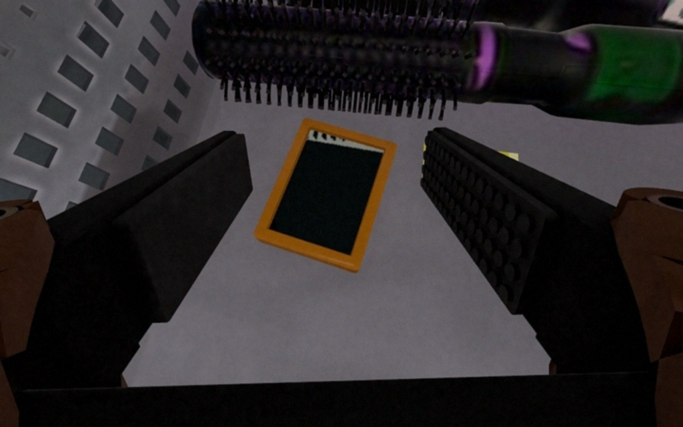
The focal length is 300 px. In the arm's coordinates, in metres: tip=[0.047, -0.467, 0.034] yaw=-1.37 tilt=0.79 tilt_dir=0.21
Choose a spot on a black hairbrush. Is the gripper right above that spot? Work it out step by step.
Black hairbrush: pixel (223, 44)
Where the gripper would land: (335, 168)
Offset right in the image ≈ -0.041 m
Offset up in the image ≈ 0.040 m
Image right, in the arm's axes = (cos(yaw), sin(yaw)) = (cos(-1.37), sin(-1.37)) = (0.199, -0.980)
Image up, in the arm's axes = (-sin(yaw), cos(yaw)) = (0.980, 0.199)
Move = offset right × image right + offset up × image up = -0.041 × (0.199, -0.980) + 0.040 × (0.980, 0.199) = (0.031, 0.048) m
Target = tip + move = (0.047, -0.467) + (0.031, 0.048) = (0.078, -0.419) m
Length of the move = √(0.031² + 0.048²) = 0.057 m
Lined up (within 0.02 m)? 0.057 ≥ 0.02, so no
